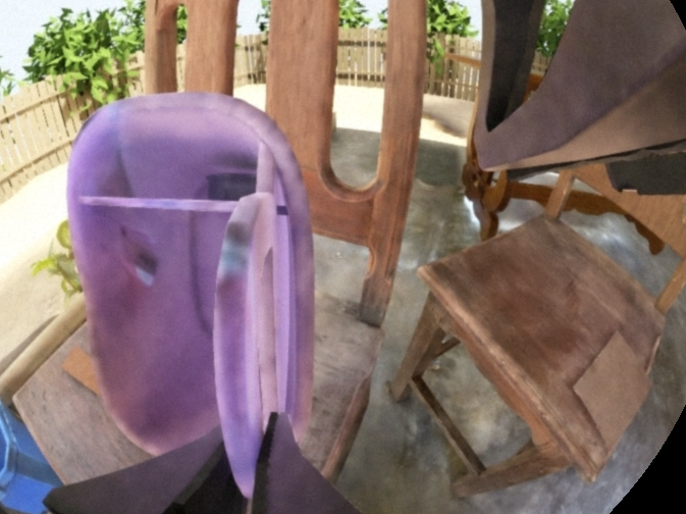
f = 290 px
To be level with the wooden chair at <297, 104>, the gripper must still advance 9 in.
